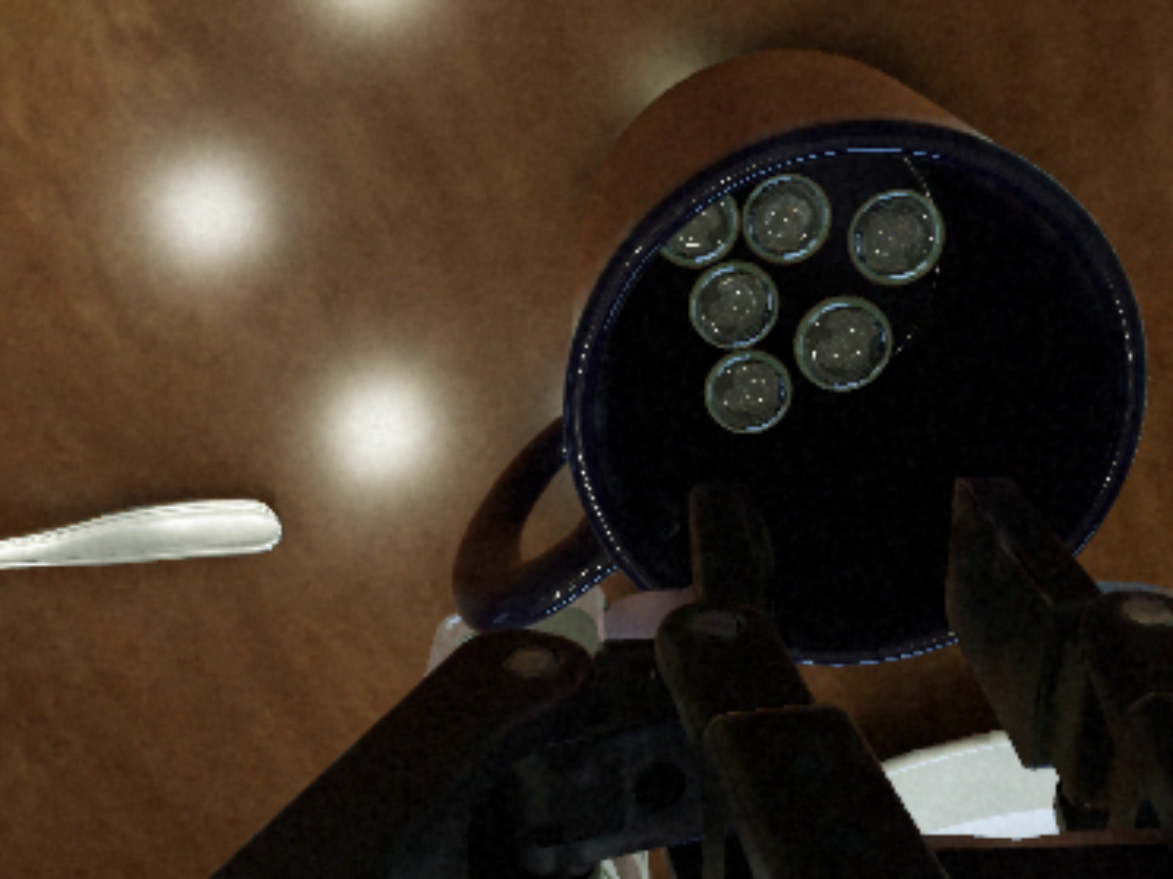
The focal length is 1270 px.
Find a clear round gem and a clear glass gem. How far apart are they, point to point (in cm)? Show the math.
Clear round gem: at (890, 232), depth: about 24.8 cm
Clear glass gem: at (719, 295), depth: about 25.3 cm
Gap across the image: about 3.5 cm
Depth gap = 25.3 - 24.8 = 0.5 cm
Straight-line distance = sqrt(gap across the image^2 + depth gap^2) = sqrt(3.5^2 + 0.5^2) = 3.5 cm
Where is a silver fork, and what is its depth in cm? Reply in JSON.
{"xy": [184, 526], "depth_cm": 28.5}
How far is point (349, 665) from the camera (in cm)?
30.7
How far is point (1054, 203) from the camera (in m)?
0.17
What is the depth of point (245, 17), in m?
0.24
